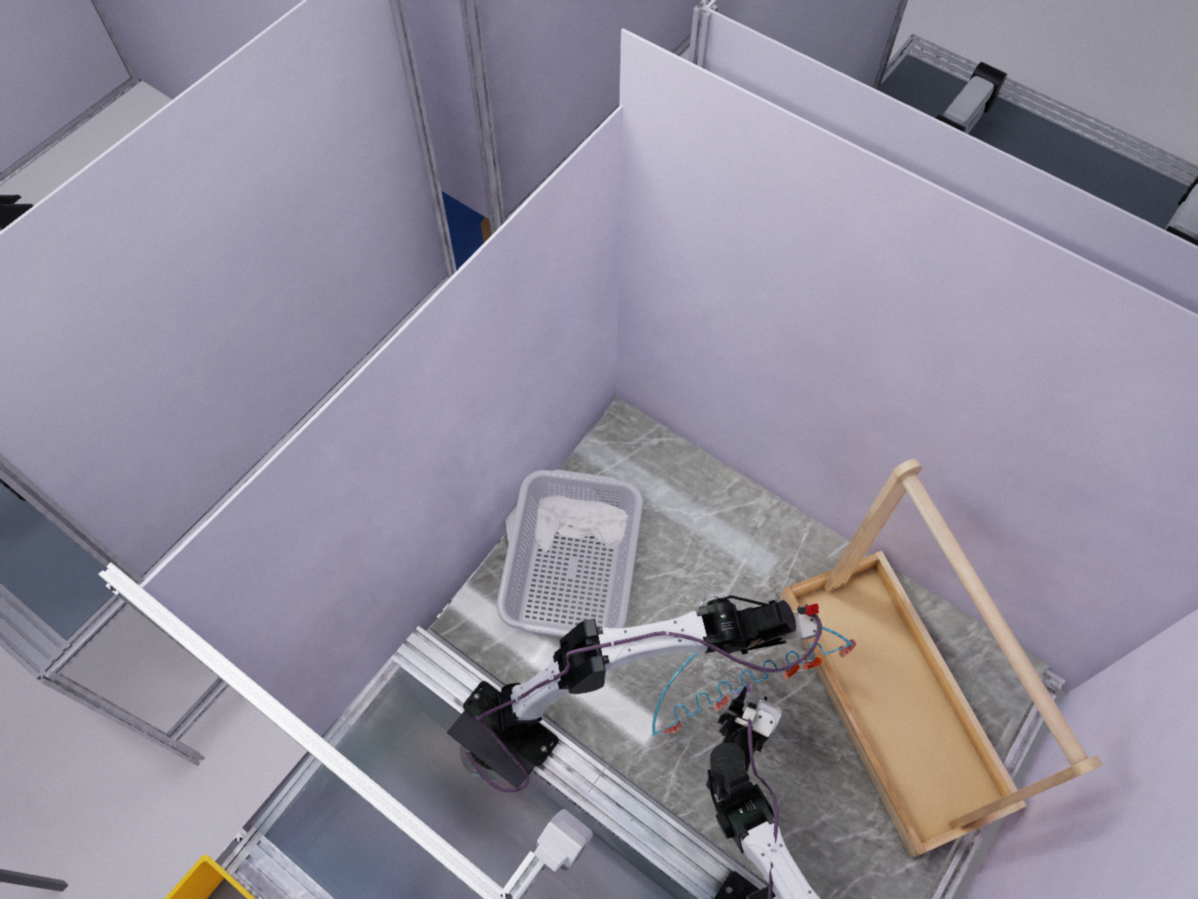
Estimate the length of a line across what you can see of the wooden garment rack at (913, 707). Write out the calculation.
Physical size ≈ 54.8 cm
Edge pixels: (846, 547), (1009, 814)
Size in the image = √((1009 - 846)² + (814 - 547)²) = 313 px
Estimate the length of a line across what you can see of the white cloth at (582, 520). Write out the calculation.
Physical size ≈ 20.4 cm
Edge pixels: (535, 524), (626, 517)
Size in the image = √((626 - 535)² + (524 - 517)²) = 91 px
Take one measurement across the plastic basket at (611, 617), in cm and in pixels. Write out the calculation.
Physical size ≈ 26.7 cm
Edge pixels: (508, 545), (634, 564)
Size in the image = √((634 - 508)² + (564 - 545)²) = 127 px
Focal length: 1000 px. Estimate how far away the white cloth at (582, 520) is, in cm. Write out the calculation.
Distance = focal length × physical size / size in the image = 1000 × 20.4 / 91 = 224.2 cm
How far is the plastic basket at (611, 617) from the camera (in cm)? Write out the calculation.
Distance = focal length × physical size / size in the image = 1000 × 26.7 / 127 = 210.2 cm
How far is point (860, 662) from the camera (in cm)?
208.0
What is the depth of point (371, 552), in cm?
173.8
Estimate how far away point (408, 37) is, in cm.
192.0
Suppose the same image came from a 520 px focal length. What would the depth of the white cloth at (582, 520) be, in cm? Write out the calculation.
Distance = focal length × physical size / size in the image = 520 × 20.4 / 91 = 116.6 cm
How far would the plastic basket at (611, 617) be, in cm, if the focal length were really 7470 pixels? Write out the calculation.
Distance = focal length × physical size / size in the image = 7470 × 26.7 / 127 = 1570.5 cm
